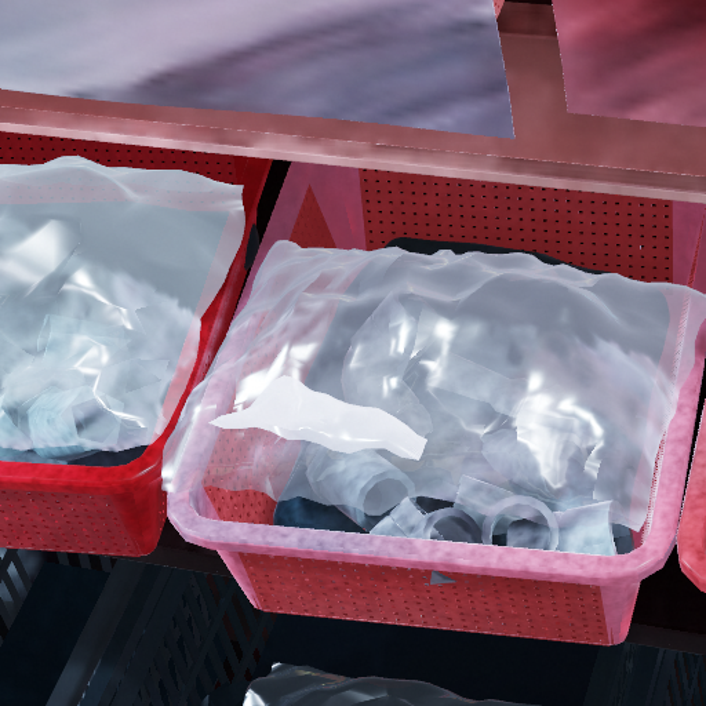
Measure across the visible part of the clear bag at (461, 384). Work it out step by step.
Real size ≈ 26.1 cm
Edges: (209, 368), (678, 399)
Apparent size = √((678 − 209)² + (399 − 368)²) = 470 px
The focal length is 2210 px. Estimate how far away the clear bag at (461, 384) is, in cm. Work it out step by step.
Depth = focal length × real size / apparent size = 2210 × 26.1 / 470 = 122.7 cm
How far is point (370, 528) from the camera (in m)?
1.26
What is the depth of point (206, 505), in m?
1.25
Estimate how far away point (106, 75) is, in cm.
99.5
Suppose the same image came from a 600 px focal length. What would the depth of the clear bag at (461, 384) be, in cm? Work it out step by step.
Depth = focal length × real size / apparent size = 600 × 26.1 / 470 = 33.3 cm
